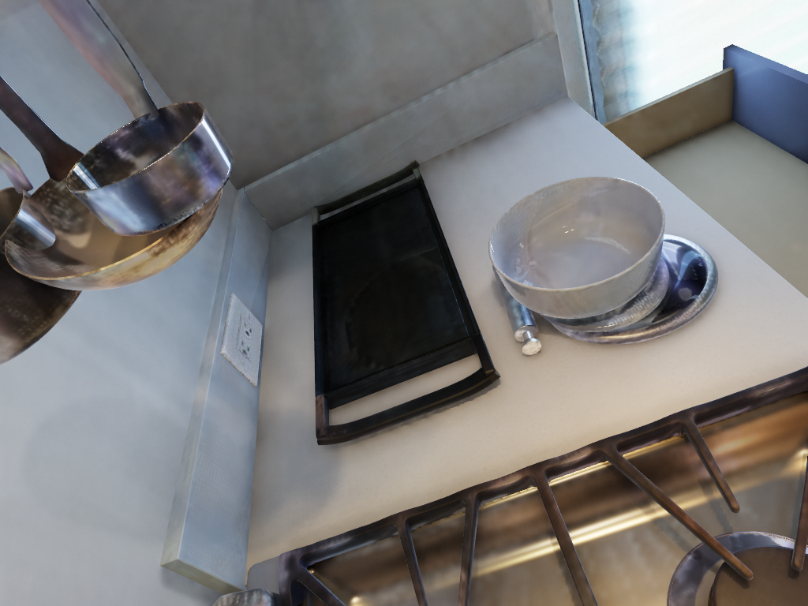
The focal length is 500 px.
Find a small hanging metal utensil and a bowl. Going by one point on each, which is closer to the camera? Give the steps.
Small hanging metal utensil: pixel (135, 174), depth: about 14.7 cm
Bowl: pixel (585, 248), depth: about 59.2 cm
Comparison: 14.7 < 59.2
Answer: small hanging metal utensil
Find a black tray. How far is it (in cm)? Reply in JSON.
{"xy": [381, 276], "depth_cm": 73.6}
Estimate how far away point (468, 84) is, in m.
0.886
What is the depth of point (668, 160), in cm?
97.4
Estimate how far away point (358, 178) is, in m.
0.970
